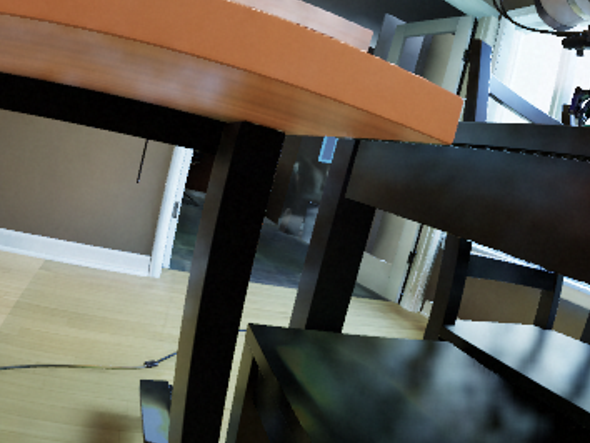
When pixel (315, 308) and pixel (492, 317) are compared by camera distance, the farther is pixel (492, 317).
Depth-wise, of pixel (344, 438) and pixel (132, 175), the nearer is pixel (344, 438).
Pixel (74, 353) appears at a camera distance of 109.9 cm.
Looking at pixel (170, 295) and pixel (454, 393), what sits nearer the lens is pixel (454, 393).
